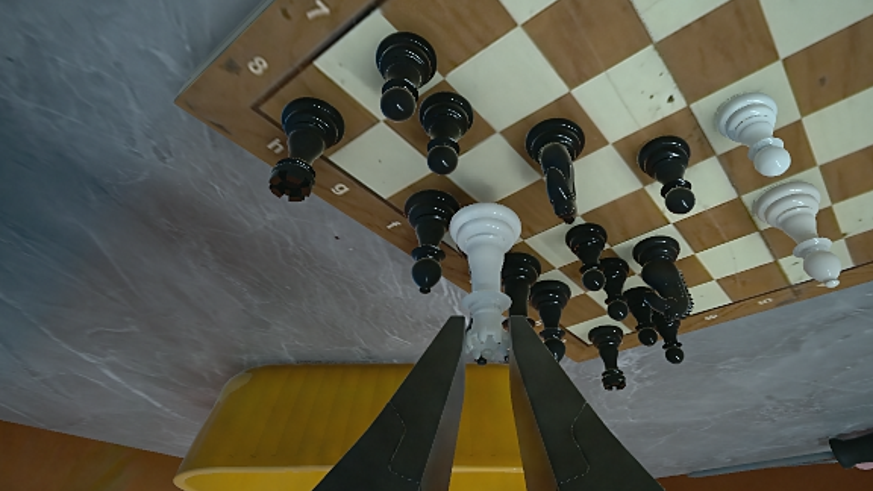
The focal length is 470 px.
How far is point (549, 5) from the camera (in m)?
0.117
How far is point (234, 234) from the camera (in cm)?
20.9
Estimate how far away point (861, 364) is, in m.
0.316
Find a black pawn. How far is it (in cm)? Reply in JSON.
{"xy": [402, 59], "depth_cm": 11.9}
